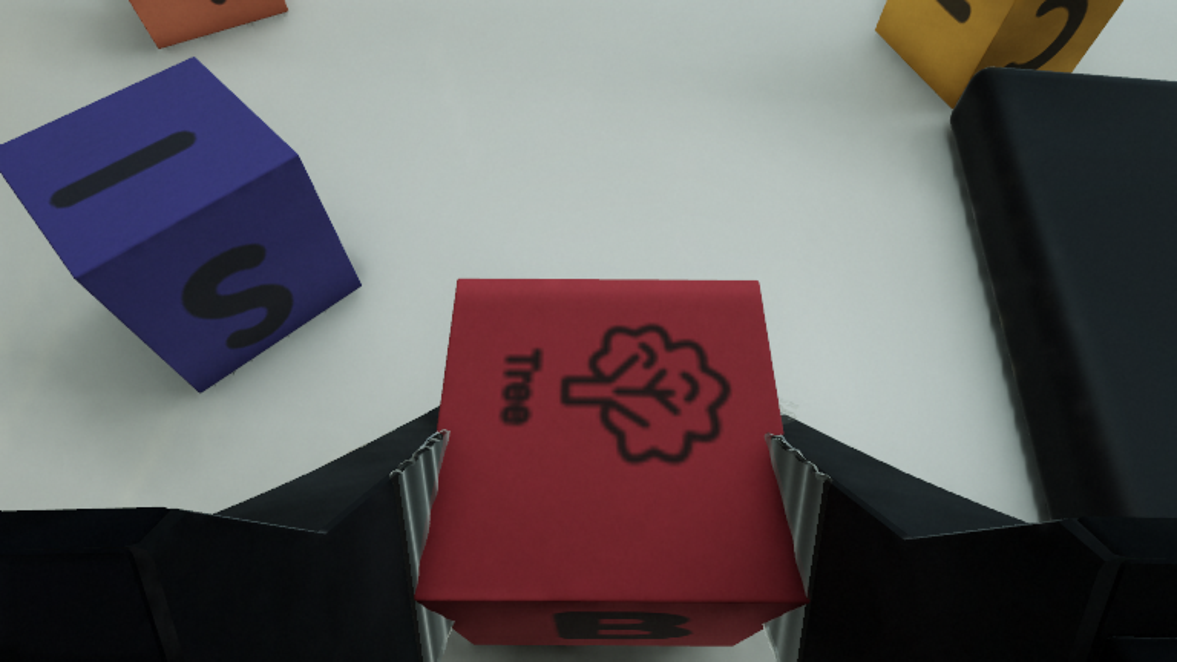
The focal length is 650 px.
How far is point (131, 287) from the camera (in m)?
0.14
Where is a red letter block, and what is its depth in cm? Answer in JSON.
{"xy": [557, 506], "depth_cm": 8.7}
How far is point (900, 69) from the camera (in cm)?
24.0
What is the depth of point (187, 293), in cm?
14.6
